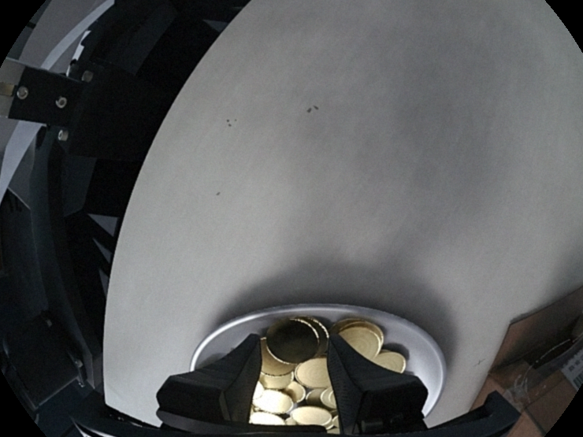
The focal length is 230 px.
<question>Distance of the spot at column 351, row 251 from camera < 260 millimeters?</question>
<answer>Yep</answer>
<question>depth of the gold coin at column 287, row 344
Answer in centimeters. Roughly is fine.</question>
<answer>13</answer>
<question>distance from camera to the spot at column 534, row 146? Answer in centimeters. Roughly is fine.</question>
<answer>10</answer>
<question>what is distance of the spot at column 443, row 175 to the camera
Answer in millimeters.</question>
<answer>114</answer>
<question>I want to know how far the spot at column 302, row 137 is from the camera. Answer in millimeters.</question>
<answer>122</answer>
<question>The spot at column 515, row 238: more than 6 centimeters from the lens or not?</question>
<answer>Yep</answer>
